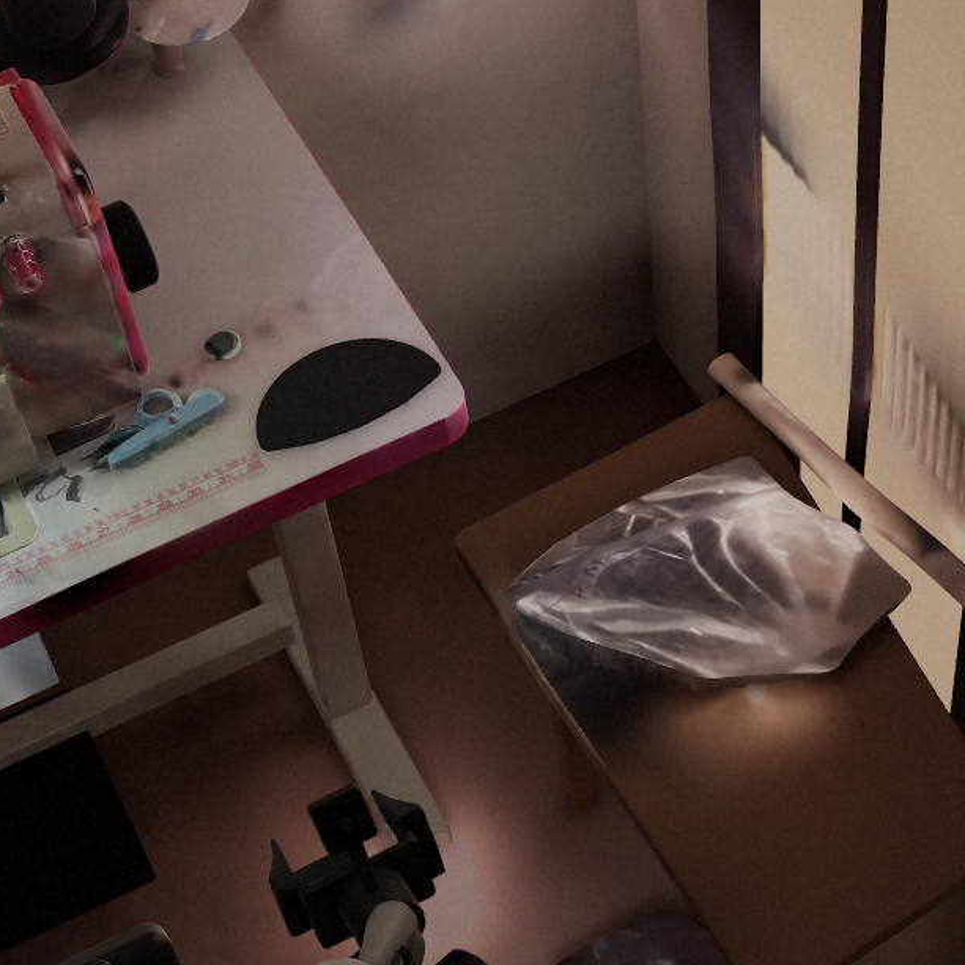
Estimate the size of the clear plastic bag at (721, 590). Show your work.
Physical size ≈ 25.7 cm
Edges: (581, 661), (851, 525)
Size in the image = √((851 - 581)² + (661 - 525)²) = 302 px
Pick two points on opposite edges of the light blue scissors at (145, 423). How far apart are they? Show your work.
Physical size ≈ 11.1 cm
Edges: (85, 459), (206, 388)
Size in the image = √((206 - 85)² + (459 - 388)²) = 140 px
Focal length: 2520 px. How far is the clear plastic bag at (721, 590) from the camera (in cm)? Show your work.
Depth = focal length · physical size / size in the image = 2520 · 25.7 / 302 = 214.5 cm
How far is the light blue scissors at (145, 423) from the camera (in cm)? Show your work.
Depth = focal length · physical size / size in the image = 2520 · 11.1 / 140 = 199.8 cm
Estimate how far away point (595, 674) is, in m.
2.160
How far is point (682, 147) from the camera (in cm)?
261.2
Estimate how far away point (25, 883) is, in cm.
258.1
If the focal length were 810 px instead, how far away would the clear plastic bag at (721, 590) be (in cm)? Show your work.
Depth = focal length · physical size / size in the image = 810 · 25.7 / 302 = 68.9 cm
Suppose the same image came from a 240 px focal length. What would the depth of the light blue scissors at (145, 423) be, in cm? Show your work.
Depth = focal length · physical size / size in the image = 240 · 11.1 / 140 = 19.0 cm
